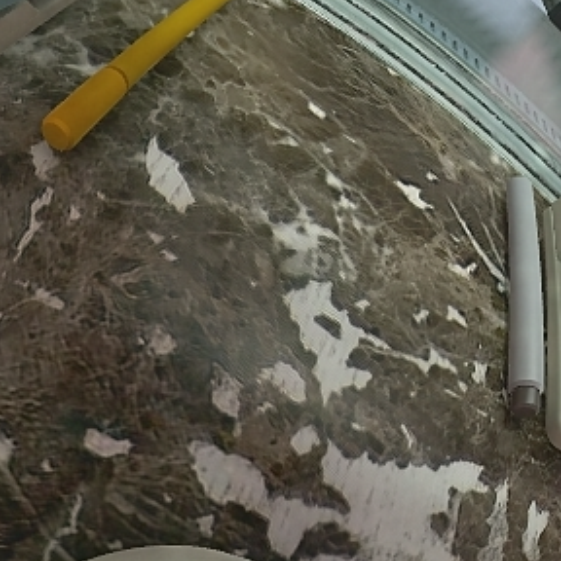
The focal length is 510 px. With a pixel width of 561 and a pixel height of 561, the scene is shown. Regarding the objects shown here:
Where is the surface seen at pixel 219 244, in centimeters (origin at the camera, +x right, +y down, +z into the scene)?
(-1.8, -1.1, 15.1)

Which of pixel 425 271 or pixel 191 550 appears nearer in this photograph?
pixel 191 550

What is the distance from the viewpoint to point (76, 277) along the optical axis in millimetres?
124

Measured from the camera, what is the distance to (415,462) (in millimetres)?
150

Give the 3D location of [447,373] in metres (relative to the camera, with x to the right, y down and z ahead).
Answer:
(0.060, 0.033, 0.175)

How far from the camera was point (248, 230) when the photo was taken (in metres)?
0.16

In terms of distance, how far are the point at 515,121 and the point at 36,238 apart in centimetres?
31.8

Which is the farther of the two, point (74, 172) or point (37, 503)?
point (74, 172)

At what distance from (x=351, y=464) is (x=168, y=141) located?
0.377 feet

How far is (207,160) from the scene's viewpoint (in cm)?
16.3

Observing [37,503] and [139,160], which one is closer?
[37,503]

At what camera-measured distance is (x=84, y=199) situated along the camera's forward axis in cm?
13.4

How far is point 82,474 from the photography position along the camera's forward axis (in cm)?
10.4

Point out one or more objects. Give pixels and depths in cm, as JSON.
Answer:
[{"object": "light grey marker", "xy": [524, 236], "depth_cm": 22.4}, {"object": "yellow marker", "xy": [149, 53], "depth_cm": 15.7}]

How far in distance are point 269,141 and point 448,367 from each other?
105 mm

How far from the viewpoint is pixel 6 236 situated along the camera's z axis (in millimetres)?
118

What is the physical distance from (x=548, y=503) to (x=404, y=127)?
182 mm

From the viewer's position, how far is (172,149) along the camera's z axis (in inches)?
6.23
